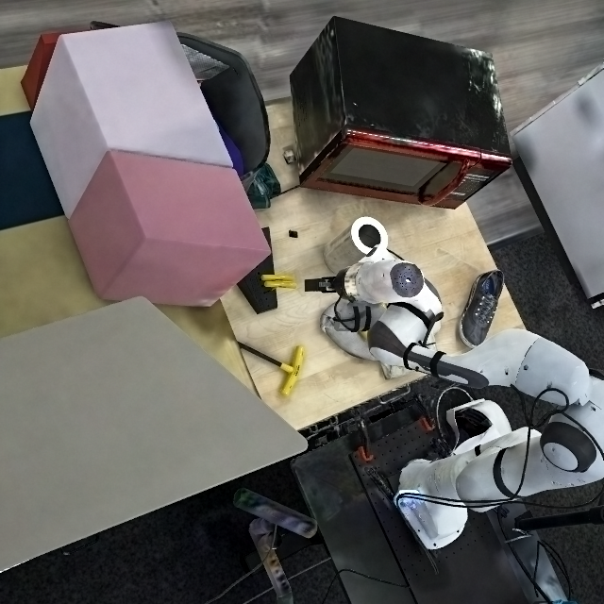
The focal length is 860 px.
What's the camera depth reading for point column 300, row 459? -> 2.1 m.
Find the depth of the rectangular box at pixel column 126, row 95. -> 1.4 m.
Who's farther from the camera here, point column 204, row 186 or the black microwave at pixel column 436, row 136? -> The black microwave at pixel column 436, row 136.
For my depth test, please say which of point column 512, row 514 and point column 261, row 253 is the farther object. -> Point column 512, row 514.
